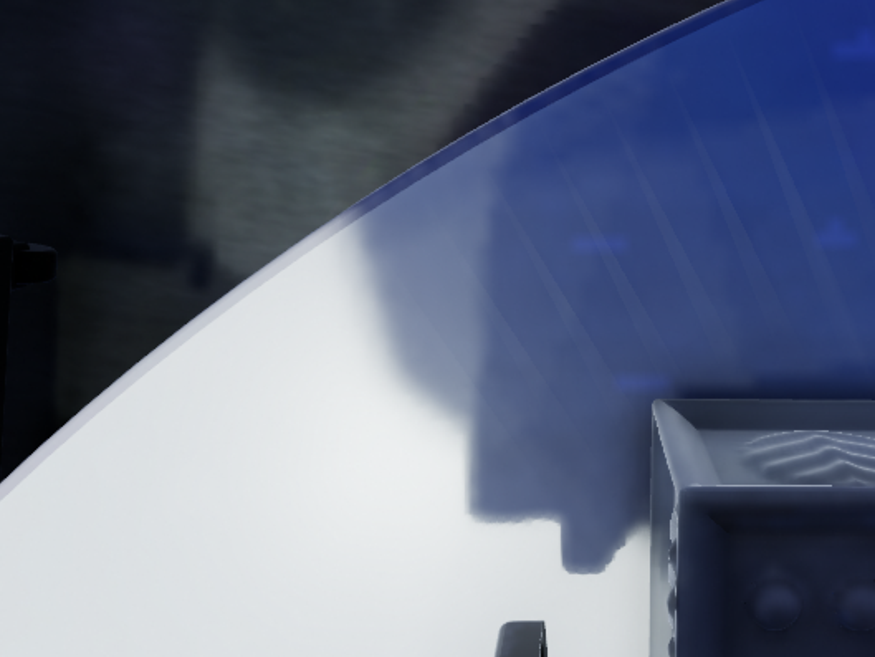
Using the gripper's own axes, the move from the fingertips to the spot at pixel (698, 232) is 1.1 cm left, 6.4 cm up and 3.0 cm forward.
